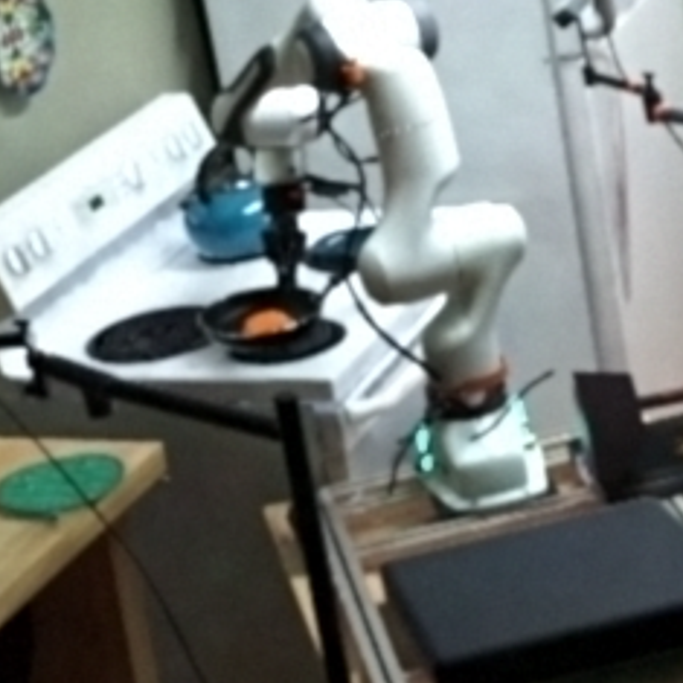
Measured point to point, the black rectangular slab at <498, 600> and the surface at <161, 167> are 148 cm apart.
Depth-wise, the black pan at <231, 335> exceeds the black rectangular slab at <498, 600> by 72 cm.
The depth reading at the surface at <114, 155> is 404 cm.
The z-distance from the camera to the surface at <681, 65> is 477 cm.
